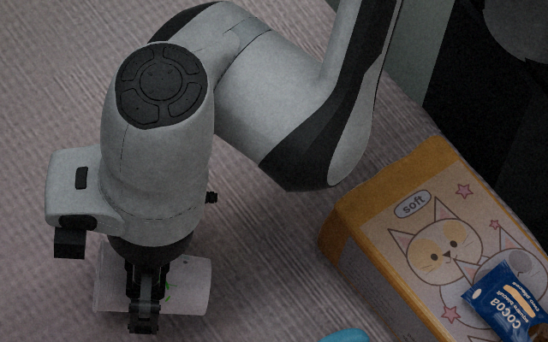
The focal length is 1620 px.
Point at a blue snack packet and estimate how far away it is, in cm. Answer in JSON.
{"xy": [519, 315], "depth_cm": 143.4}
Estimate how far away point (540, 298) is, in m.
1.466
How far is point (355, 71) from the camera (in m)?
1.212
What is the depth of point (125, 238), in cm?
132.1
